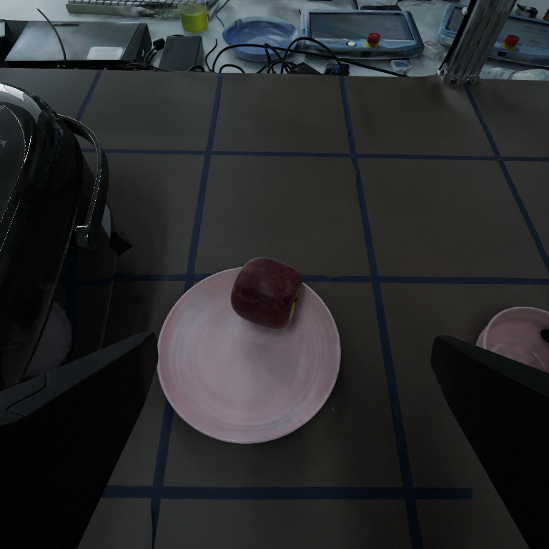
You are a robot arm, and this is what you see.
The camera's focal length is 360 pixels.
[request] Is the dark red apple's width under 2 inches?
Options: No | Yes
[reply] No
[request] How far does the teach pendant at (399, 38) lie from the point of view of this shot?
Options: 69 inches | 36 inches
[reply] 36 inches
